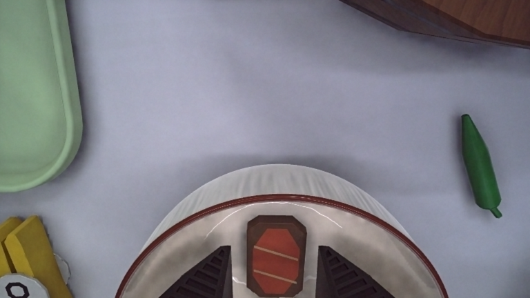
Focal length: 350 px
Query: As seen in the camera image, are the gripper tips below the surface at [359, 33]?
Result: yes
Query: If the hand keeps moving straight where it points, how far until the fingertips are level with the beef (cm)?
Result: 1.0 cm
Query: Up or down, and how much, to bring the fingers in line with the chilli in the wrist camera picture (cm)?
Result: 4.1 cm up
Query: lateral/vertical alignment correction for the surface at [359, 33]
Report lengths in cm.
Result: 3.5 cm to the right and 9.5 cm up
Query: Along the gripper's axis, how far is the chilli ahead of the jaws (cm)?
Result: 2.2 cm
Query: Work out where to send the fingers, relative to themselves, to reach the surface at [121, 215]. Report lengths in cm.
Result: 7.5 cm to the left, 0.9 cm up and 3.0 cm forward
